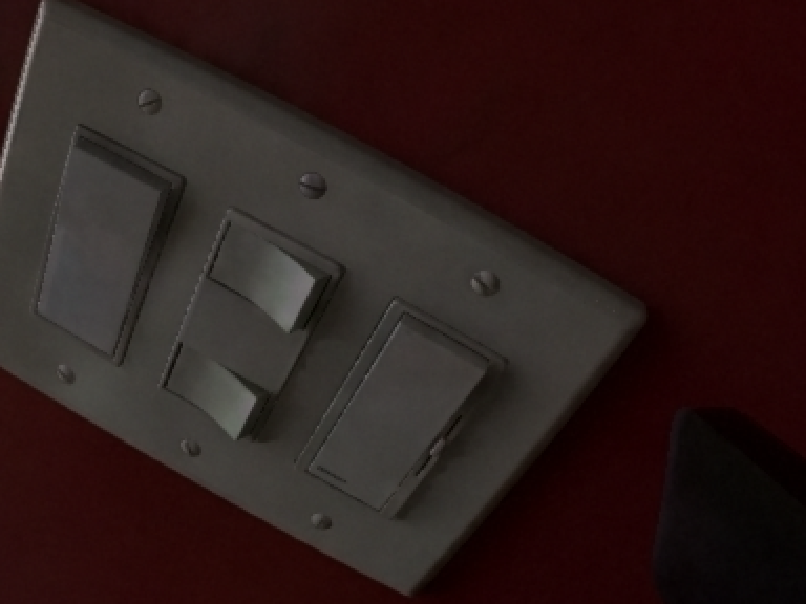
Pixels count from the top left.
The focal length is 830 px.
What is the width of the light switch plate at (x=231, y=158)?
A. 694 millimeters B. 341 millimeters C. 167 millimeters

C

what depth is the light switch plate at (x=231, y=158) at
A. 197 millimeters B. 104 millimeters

A

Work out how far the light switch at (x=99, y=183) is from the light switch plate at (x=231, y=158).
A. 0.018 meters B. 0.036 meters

B

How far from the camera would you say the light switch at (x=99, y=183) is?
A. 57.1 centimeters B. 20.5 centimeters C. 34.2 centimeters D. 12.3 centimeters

B

